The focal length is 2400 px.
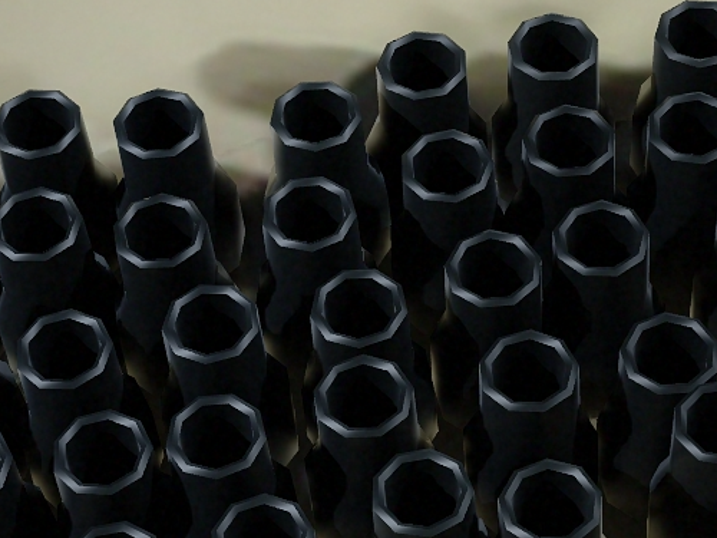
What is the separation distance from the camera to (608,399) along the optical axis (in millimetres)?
456

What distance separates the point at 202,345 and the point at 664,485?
0.09 metres

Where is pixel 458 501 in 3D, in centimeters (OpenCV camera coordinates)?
(1.7, 4.1, 41.8)

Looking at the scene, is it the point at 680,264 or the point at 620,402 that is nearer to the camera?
the point at 620,402

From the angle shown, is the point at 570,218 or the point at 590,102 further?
the point at 590,102

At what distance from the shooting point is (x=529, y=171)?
1.521ft

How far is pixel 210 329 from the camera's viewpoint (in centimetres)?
45.7

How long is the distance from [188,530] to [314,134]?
91 mm

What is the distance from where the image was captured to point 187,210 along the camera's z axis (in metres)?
0.46

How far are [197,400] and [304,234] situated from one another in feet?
0.18

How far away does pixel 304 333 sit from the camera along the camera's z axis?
0.47 metres

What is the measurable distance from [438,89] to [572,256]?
0.04 metres

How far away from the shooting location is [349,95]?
473 millimetres

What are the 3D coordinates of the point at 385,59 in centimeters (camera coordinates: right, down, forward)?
(0.5, -4.2, 47.8)

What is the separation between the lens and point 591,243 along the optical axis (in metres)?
0.46

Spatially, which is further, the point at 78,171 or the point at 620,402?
the point at 78,171

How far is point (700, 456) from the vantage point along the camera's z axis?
419 mm

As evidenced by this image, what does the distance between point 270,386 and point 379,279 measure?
31mm

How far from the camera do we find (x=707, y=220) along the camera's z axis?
47.2 cm

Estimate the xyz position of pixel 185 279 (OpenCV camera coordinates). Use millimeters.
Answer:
(-33, 2, 457)

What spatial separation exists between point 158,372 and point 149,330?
11mm
